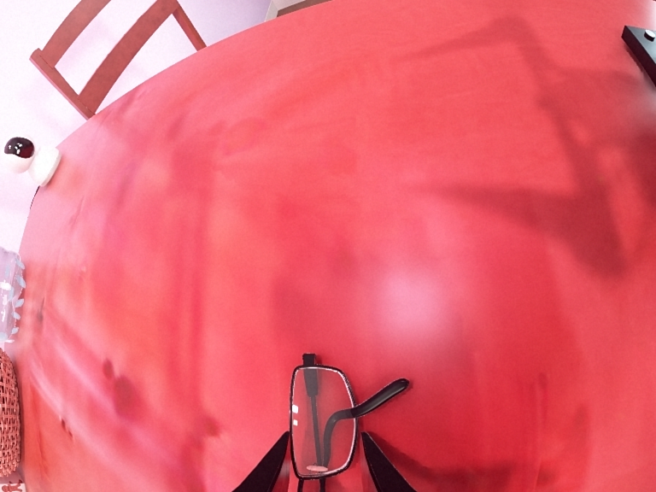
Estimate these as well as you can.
Q: Please compare the point at (444, 63) and the glasses at (330, 424) and say which is nearer to the camera.
A: the glasses at (330, 424)
Q: How far away does the point at (353, 130) sit from the point where this was shot?
A: 0.166 m
Q: what is distance of the point at (370, 289) to the camera
A: 0.135 m
Q: Compute the depth of the point at (135, 338) in camera coordinates.
A: 0.181 m
Q: Give the depth of the point at (469, 264) relative to the camera.
A: 0.122 m
